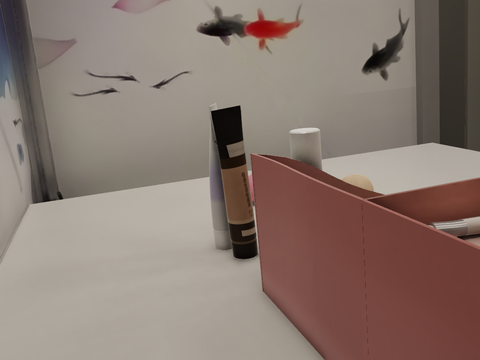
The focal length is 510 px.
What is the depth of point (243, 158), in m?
0.47
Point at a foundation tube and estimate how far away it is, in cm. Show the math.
Location: (237, 221)
Edge pixels: (225, 108), (244, 242)
Size in pixels = sqrt((244 - 225)**2 + (242 - 108)**2) = 135 px
True size ~ 12.3 cm
Depth = focal length * true size / size in pixels = 510 * 12.3 / 135 = 46.5 cm
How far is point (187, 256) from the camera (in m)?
0.50
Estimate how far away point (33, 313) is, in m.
0.41
